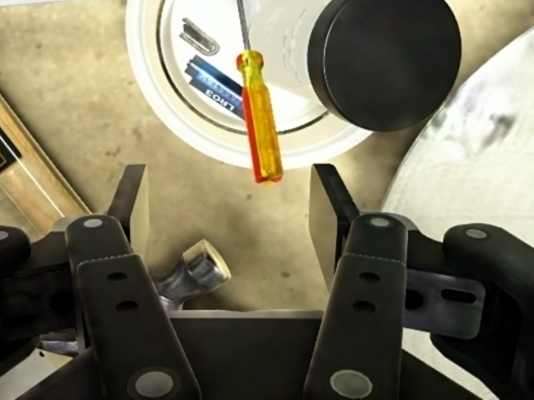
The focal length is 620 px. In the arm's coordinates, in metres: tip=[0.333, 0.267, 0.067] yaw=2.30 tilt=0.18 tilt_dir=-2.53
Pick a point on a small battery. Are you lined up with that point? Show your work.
Small battery: pixel (219, 81)
Going straight down, the gripper lands at: (220, 153)
Offset right in the image ≈ 0.001 m
Offset up in the image ≈ 0.027 m
Image right, in the arm's axes = (cos(yaw), sin(yaw)) = (cos(2.30), sin(2.30)) = (-0.666, 0.746)
Image up, in the arm's axes = (-sin(yaw), cos(yaw)) = (-0.746, -0.666)
Move = offset right × image right + offset up × image up = 0.001 × (-0.666, 0.746) + 0.027 × (-0.746, -0.666) = (-0.021, -0.017) m
New position = tip + move = (0.333, 0.267) + (-0.021, -0.017) = (0.312, 0.250) m
Distance to move = √((-0.021)² + (-0.017)²) = 0.027 m
Lined up (within 0.02 m)? 0.027 ≥ 0.02, so no
